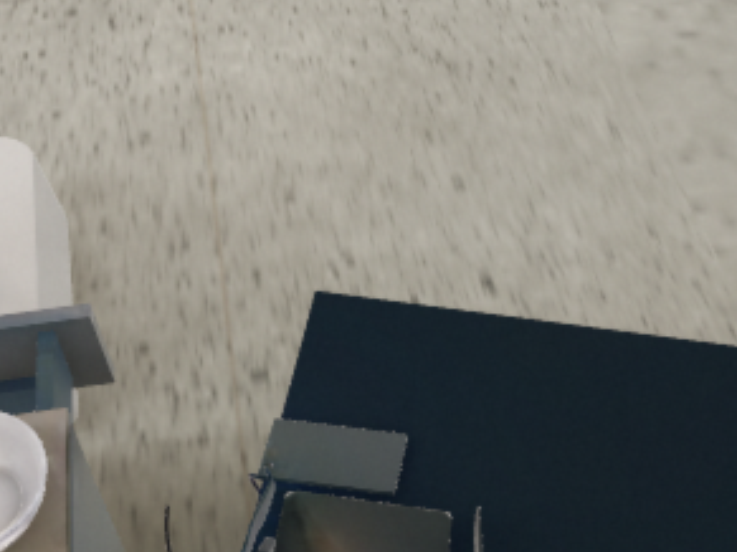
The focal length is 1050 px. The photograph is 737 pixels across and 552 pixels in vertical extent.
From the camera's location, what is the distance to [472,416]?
3.912 ft

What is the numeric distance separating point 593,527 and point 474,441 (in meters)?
0.156

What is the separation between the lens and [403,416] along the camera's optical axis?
46.89 inches

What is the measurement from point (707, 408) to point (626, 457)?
11.9cm

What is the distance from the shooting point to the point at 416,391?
121.0 centimetres

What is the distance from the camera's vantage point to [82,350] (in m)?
1.238

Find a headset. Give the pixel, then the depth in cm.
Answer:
(322, 530), 105.3 cm

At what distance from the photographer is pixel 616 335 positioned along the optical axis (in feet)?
4.137

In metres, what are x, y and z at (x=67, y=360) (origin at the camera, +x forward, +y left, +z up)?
(1.249, 0.356, -0.100)

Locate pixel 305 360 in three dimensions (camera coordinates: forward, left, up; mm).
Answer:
(1232, 73, -99)

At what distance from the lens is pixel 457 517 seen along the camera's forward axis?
44.14 inches

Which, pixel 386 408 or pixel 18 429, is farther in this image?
pixel 386 408

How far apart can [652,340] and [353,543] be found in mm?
453

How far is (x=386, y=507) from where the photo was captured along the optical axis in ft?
3.521

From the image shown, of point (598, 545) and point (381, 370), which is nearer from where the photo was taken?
point (598, 545)

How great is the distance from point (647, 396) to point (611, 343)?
0.078 m

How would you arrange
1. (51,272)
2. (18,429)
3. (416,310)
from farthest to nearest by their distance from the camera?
(51,272), (416,310), (18,429)

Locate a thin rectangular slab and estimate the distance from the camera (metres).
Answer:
(350, 454), 1.152 metres

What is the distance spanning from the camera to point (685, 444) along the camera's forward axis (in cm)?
117.7
